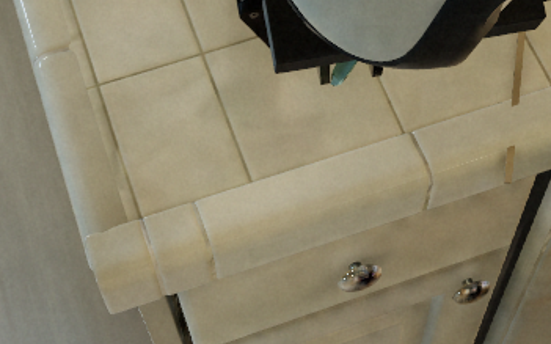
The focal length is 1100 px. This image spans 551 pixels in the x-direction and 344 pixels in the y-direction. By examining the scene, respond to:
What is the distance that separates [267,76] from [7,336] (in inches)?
40.17

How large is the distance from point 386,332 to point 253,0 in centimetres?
48.8

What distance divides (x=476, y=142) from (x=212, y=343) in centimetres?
28.8

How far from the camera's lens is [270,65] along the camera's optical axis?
31.44 inches

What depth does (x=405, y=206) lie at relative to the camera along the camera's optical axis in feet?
2.534

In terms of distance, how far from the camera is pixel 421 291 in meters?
0.970

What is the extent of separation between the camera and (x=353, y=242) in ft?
2.697

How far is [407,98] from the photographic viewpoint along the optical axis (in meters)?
0.782

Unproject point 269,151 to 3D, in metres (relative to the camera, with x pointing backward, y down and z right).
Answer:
(-0.766, -0.014, -0.004)

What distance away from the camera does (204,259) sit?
0.738m

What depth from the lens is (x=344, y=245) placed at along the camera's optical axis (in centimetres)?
82.1

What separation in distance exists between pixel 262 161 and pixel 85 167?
0.402 feet

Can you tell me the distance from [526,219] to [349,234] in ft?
0.708

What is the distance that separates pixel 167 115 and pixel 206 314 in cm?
16.4

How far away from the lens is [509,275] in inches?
41.23

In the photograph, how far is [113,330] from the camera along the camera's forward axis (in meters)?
1.674

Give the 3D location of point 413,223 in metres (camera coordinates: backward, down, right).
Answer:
(-0.830, 0.039, 0.104)

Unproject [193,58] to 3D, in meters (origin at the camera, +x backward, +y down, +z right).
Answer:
(-0.804, -0.082, -0.059)
